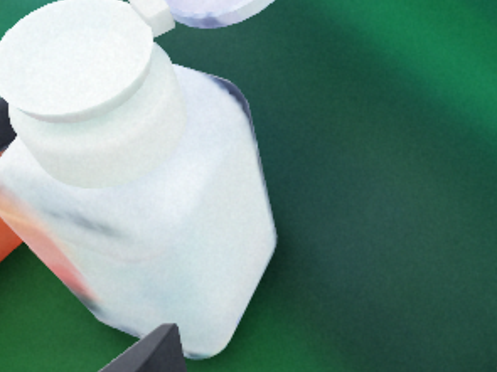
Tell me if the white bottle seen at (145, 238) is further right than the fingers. No
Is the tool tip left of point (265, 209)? No
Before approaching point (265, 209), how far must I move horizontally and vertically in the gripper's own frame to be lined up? Left 23 mm and down 27 mm
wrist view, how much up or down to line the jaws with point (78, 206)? Up 3 mm
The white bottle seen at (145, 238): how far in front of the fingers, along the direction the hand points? 40 mm
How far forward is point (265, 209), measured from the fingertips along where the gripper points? 98 mm
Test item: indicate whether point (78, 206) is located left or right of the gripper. Left
